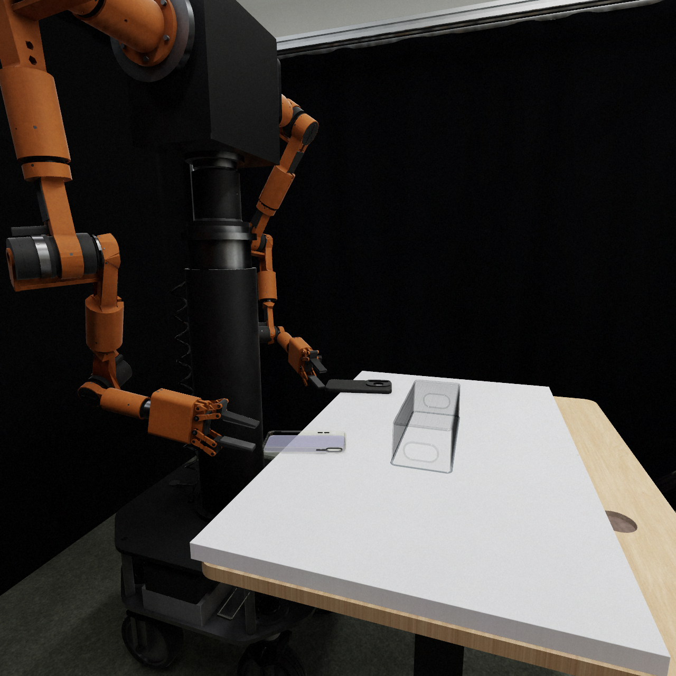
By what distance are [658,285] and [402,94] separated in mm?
1235

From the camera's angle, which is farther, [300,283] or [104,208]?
[300,283]

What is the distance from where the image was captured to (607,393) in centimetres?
179.9

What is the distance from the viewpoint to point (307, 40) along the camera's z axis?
1.715m

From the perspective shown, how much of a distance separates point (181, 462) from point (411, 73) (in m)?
1.994

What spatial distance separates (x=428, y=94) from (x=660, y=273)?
44.39 inches

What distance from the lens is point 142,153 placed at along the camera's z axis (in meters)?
1.766

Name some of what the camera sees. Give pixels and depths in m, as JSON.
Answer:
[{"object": "translucent lavender phone case", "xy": [321, 445], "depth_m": 0.795}, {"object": "black phone case", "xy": [353, 383], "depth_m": 1.130}, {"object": "clear plastic tray", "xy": [424, 399], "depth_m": 0.821}]

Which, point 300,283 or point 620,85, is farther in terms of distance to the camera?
point 300,283

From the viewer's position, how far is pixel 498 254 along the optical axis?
1.876 metres

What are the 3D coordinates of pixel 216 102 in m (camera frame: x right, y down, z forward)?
(-0.220, -0.427, 0.797)

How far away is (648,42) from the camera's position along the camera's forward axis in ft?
4.905

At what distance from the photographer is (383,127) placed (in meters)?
1.852

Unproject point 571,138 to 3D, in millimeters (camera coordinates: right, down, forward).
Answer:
(872, -748, 1643)

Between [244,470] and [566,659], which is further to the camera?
[244,470]

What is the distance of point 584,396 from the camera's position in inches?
73.27

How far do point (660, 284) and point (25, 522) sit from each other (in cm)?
235.2

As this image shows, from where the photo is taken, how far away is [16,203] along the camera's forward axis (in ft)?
4.302
